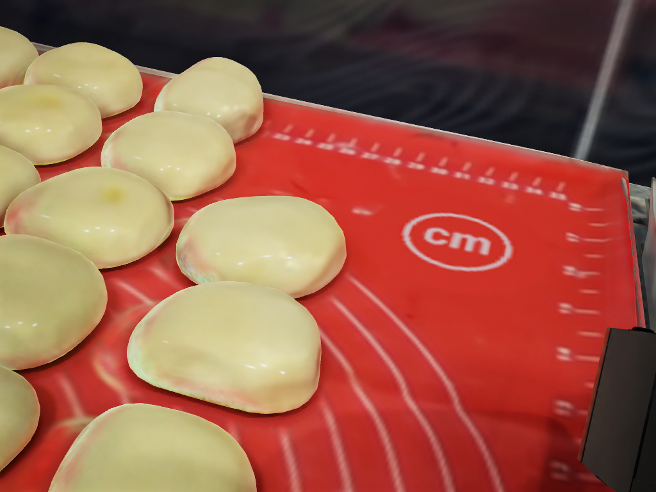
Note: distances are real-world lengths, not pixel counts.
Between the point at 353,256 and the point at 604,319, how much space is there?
8.7 cm

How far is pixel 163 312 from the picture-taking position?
232 millimetres

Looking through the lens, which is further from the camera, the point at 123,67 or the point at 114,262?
the point at 123,67

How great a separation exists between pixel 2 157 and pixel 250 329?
0.12 meters

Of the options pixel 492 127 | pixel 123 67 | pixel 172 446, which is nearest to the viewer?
pixel 172 446

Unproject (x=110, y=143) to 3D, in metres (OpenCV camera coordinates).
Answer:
(-0.081, -0.038, 0.317)

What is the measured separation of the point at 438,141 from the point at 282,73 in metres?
0.11

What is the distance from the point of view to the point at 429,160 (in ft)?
1.20

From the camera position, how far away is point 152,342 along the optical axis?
0.734 feet

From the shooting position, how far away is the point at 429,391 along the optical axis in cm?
24.0

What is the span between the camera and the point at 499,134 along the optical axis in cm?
42.1

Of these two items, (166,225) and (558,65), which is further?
(558,65)

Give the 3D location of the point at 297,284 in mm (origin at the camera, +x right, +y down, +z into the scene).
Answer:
(-10, 12, 265)

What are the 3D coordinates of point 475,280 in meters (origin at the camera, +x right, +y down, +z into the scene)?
(0.051, 0.012, 0.292)

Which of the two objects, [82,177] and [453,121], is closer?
[82,177]

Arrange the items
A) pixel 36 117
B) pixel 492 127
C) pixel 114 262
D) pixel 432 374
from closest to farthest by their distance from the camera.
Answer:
pixel 432 374
pixel 114 262
pixel 36 117
pixel 492 127

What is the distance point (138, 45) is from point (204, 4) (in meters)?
0.05

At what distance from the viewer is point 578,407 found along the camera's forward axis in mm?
240

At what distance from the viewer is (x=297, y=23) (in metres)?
0.42

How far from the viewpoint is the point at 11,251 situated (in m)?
0.24

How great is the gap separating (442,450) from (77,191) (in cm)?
14.1

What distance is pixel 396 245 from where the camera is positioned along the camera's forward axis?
307 mm

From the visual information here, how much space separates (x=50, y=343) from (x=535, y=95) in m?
0.27
